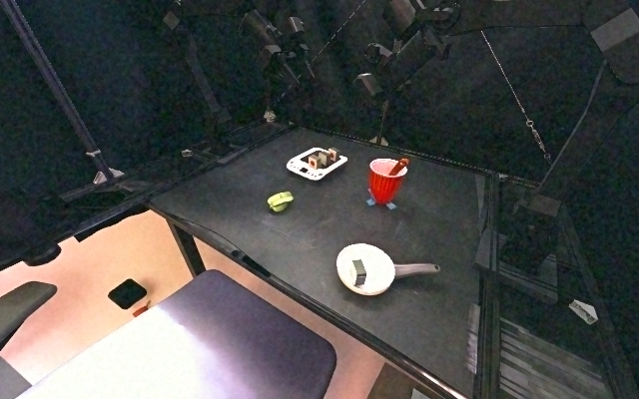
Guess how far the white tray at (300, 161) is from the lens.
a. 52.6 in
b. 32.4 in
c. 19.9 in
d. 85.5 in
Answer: b
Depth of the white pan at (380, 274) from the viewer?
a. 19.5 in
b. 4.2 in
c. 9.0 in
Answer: a
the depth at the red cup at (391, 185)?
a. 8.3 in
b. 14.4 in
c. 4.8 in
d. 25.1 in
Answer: d
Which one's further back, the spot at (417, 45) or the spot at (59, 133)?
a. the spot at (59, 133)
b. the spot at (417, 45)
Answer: a
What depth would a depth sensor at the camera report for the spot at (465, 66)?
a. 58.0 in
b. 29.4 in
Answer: b
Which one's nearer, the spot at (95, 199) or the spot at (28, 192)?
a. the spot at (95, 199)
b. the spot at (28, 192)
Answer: b
